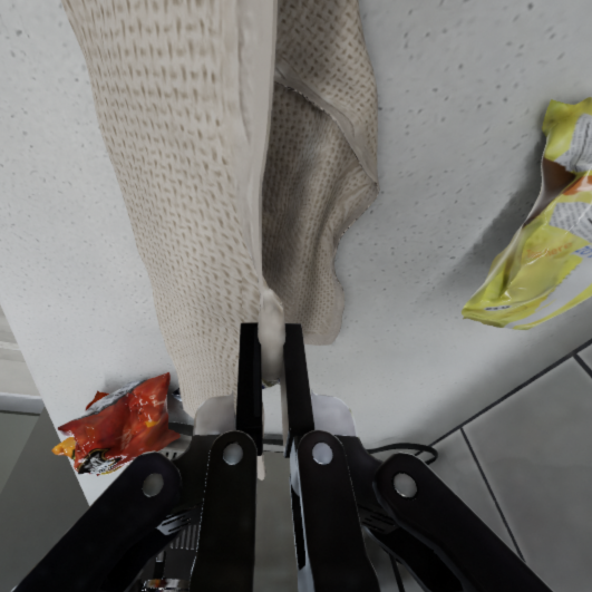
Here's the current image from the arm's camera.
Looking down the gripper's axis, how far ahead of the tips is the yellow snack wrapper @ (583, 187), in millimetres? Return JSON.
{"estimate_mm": 99}

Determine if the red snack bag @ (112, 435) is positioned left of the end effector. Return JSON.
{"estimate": true}

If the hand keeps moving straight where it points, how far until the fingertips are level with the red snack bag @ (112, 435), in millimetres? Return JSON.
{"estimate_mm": 75}

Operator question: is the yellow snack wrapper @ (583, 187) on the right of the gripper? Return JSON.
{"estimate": true}

